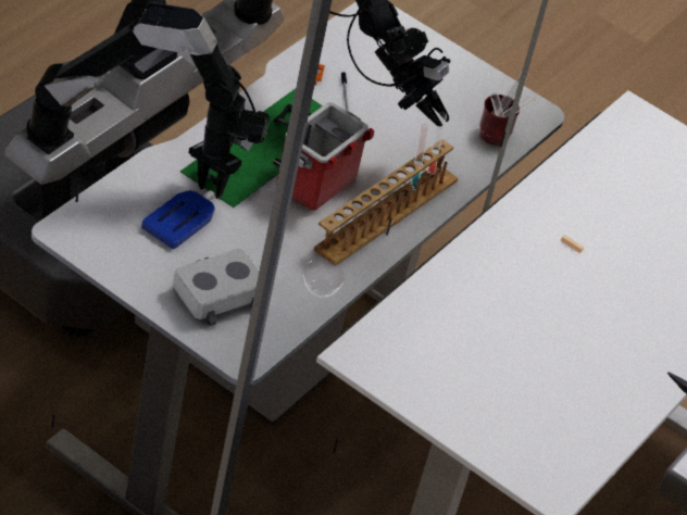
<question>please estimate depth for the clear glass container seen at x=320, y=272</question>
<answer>about 432 centimetres</answer>
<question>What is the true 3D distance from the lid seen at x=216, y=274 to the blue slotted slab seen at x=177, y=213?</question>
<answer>about 22 centimetres</answer>
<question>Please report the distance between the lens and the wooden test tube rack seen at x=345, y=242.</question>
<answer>about 436 centimetres</answer>
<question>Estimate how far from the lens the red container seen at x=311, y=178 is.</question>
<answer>about 441 centimetres</answer>
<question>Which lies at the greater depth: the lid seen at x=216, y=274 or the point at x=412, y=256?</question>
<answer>the point at x=412, y=256</answer>
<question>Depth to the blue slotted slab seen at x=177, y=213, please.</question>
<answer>about 437 centimetres</answer>
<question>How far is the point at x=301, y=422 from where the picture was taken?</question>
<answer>about 504 centimetres</answer>
